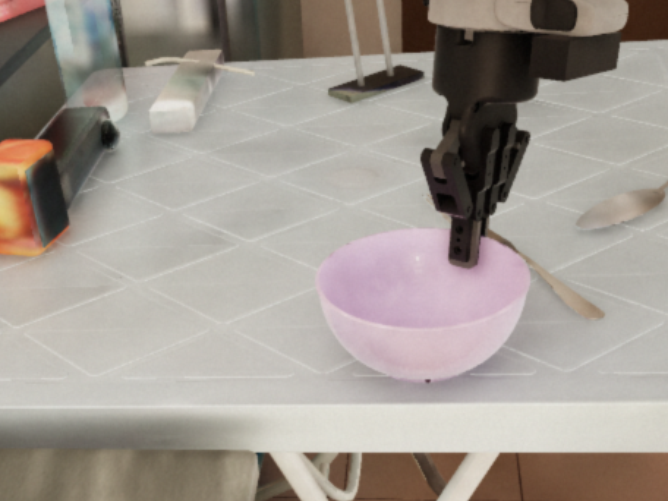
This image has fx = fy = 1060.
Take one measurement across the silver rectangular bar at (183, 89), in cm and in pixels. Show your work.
True span ≈ 5.6 cm
Edges: (168, 81), (206, 102)
Span in the image = sqrt((206 - 168)^2 + (102 - 81)^2) = 43 px
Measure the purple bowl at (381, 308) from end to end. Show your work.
True span ≈ 13.6 cm
Edges: (321, 304), (524, 304)
Span in the image = 524 - 321 = 203 px
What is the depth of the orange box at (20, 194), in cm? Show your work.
True span ≈ 11.1 cm
Edges: (8, 139), (34, 256)
Span in the image = sqrt((34 - 8)^2 + (256 - 139)^2) = 120 px
Distance = focal length * true span / span in the image = 1060 * 11.1 / 120 = 98.0 cm
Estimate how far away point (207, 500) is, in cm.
66.8
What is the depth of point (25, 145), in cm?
97.3
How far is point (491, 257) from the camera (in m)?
0.79
